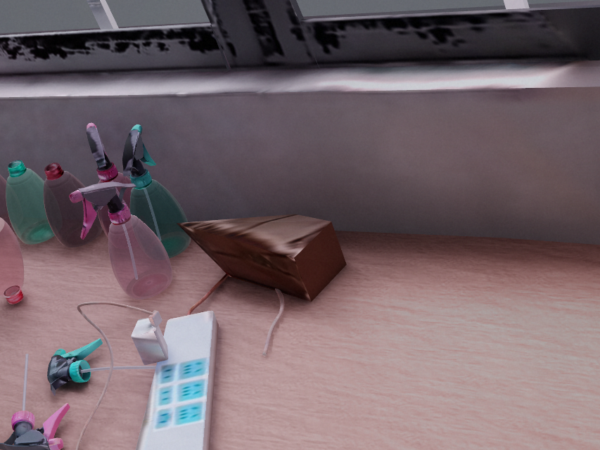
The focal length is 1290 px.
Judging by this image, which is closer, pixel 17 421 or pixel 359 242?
pixel 17 421

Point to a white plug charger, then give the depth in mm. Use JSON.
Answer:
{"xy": [155, 346], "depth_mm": 1701}

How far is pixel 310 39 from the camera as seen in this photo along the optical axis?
1798 mm

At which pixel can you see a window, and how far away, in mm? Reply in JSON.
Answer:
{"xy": [501, 36], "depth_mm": 1648}

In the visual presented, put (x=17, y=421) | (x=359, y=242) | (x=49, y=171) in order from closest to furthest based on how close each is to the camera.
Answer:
(x=17, y=421)
(x=359, y=242)
(x=49, y=171)

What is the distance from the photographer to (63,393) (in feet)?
5.785

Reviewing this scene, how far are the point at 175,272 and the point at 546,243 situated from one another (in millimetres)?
556

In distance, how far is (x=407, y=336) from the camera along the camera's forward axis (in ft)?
5.443

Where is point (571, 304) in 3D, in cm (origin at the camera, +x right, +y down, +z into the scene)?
(34.1, 9.9, 162.2)

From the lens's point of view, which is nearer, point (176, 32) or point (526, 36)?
point (526, 36)

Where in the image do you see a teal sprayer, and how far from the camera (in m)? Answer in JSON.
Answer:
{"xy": [58, 376], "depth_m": 1.771}

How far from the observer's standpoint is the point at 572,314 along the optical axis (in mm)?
1605

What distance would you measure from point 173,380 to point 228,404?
0.273 ft

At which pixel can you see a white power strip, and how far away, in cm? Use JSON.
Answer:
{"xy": [172, 426], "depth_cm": 160.1}

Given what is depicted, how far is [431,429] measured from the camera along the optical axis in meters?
1.508

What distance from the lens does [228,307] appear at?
182.0 centimetres

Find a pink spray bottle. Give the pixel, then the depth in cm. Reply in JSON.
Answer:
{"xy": [149, 278], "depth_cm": 186.7}

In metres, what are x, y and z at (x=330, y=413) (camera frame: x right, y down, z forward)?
(0.037, 0.230, 1.581)

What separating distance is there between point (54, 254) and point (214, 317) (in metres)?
0.414

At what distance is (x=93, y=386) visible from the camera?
1.758 m

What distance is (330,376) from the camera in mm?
1637

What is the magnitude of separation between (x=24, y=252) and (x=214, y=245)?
1.391 ft
